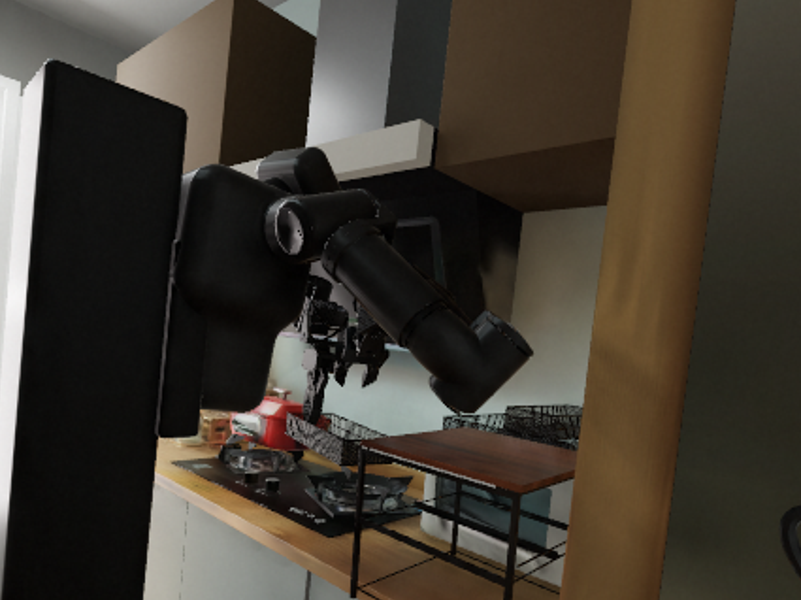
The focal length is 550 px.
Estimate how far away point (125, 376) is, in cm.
76.1
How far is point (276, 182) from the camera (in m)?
0.948
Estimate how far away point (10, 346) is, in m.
0.735
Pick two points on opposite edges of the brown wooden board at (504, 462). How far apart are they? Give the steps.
Physical size ~ 31.6 cm
Edges: (384, 435), (570, 477)
Size in the image = sqrt((570 - 384)**2 + (477 - 435)**2) = 191 px
